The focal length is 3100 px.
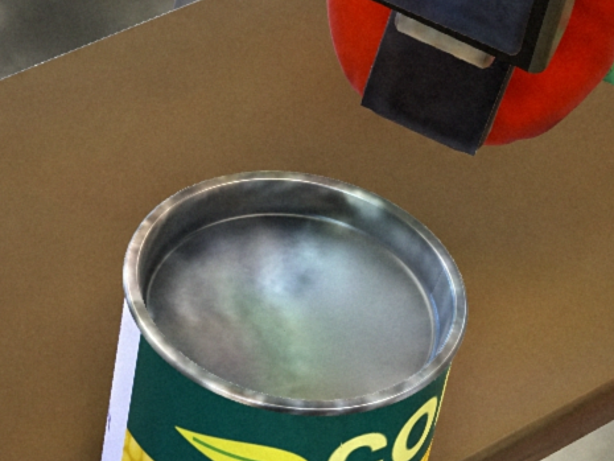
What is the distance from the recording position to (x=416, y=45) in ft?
1.640

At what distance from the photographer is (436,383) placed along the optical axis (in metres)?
0.581

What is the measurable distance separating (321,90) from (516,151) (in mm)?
48

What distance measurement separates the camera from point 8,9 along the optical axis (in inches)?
81.12

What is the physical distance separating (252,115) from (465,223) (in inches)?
2.23

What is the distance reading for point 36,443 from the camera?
62.4 cm

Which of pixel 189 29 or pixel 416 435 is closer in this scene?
pixel 416 435

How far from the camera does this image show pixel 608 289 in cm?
68.3

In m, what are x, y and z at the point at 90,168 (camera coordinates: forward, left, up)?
(0.689, 0.048, 0.014)

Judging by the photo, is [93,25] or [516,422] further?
[93,25]

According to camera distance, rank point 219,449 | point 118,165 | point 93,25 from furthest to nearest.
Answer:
point 93,25 > point 118,165 > point 219,449

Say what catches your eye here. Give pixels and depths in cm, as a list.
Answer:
- corn can [296, 326]: 59.0 cm

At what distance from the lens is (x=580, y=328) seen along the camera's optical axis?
67.3 centimetres

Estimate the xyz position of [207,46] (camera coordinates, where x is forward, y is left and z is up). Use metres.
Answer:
(0.727, 0.023, 0.043)

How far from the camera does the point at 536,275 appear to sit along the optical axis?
2.242 ft

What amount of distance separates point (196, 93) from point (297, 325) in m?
0.135

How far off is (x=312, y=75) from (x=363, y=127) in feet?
0.067

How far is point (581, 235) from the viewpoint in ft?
2.282
